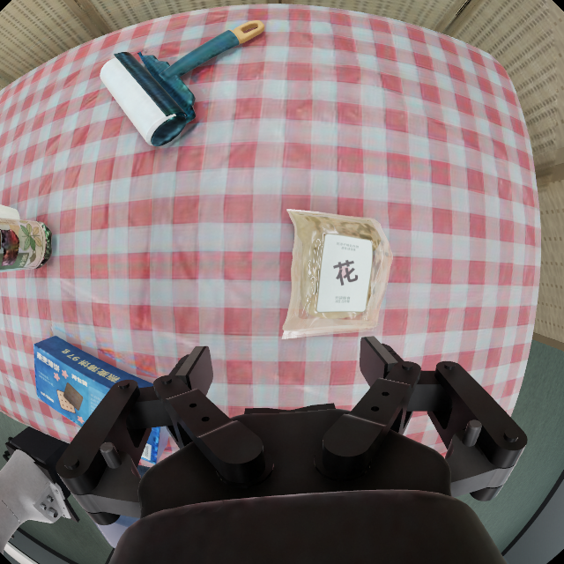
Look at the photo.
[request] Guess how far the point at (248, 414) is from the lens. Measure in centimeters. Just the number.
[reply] 8.1
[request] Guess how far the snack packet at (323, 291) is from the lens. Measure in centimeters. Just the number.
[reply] 23.5
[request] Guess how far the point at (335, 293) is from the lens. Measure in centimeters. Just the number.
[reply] 23.5
